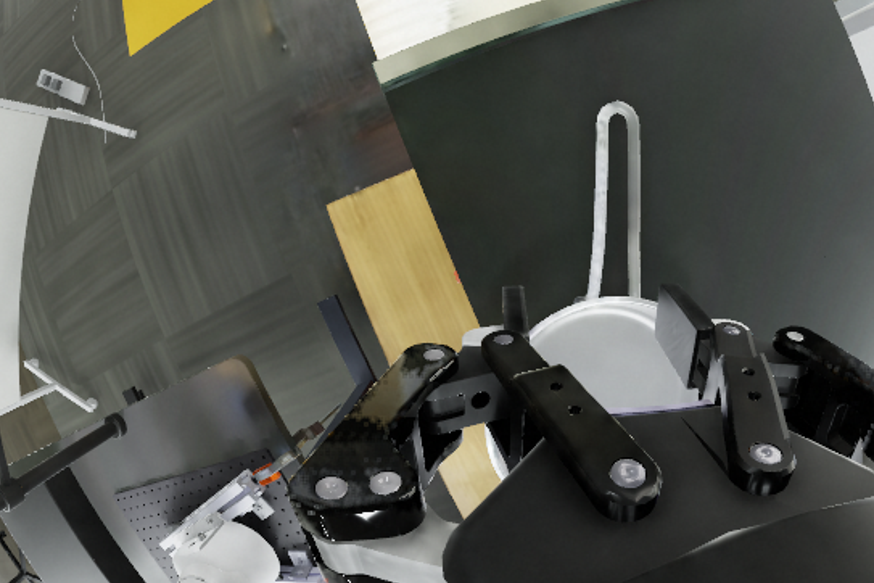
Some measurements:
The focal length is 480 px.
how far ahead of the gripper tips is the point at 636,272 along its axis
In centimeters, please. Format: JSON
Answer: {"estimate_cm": 4.3}
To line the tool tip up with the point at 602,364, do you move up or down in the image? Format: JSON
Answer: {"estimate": "down"}
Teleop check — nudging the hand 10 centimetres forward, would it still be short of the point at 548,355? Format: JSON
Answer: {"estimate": false}
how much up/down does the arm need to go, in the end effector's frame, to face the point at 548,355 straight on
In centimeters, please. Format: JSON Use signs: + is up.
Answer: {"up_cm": -5.0}
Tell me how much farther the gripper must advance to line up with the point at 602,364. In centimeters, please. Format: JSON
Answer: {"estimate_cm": 5.5}
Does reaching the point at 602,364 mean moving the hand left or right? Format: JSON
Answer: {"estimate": "right"}
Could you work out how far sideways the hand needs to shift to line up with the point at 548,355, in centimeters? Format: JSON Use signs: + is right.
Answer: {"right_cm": -0.7}
